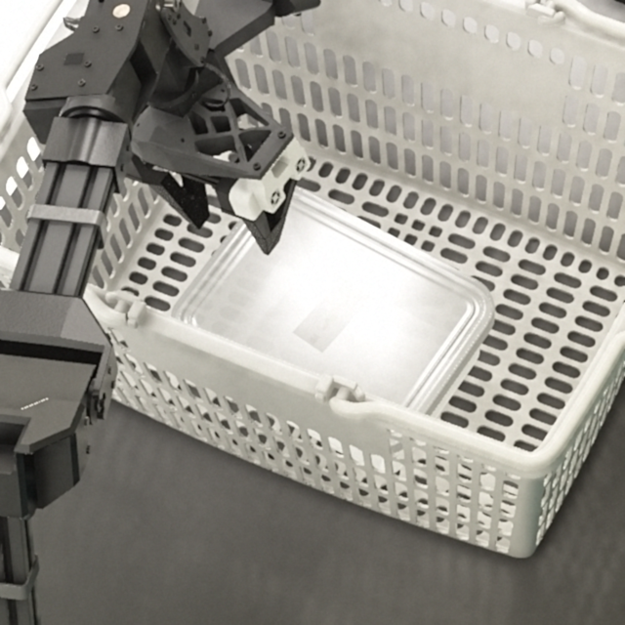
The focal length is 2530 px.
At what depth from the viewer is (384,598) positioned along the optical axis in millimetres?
1761

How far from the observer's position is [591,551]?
5.794 feet

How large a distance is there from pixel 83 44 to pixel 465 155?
18.05 inches

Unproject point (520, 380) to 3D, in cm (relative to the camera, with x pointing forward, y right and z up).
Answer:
(183.3, 15.0, -4.9)

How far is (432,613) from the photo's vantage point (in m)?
1.75

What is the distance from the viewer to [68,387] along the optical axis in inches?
55.19

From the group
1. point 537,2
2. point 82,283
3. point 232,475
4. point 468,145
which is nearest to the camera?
point 82,283

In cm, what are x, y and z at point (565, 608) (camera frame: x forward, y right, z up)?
(174.6, 17.5, -20.4)

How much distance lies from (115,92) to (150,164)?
0.19 m

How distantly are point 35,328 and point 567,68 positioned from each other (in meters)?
0.48

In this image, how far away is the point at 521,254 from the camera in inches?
74.24

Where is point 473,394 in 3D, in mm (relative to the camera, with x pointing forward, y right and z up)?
(1835, 116, -59)

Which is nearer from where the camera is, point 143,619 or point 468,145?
point 143,619

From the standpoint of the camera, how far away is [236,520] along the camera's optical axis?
5.904ft

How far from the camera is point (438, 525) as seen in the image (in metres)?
1.78

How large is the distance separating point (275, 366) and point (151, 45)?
215 millimetres

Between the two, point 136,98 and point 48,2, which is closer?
point 136,98

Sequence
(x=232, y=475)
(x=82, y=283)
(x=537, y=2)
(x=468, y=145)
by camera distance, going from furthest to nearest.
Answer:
(x=468, y=145)
(x=232, y=475)
(x=537, y=2)
(x=82, y=283)

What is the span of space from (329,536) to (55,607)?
0.20m

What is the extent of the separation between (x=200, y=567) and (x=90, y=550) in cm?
8.1

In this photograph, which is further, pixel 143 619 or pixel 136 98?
pixel 143 619

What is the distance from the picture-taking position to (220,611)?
5.791 feet

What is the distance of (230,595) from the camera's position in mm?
1771
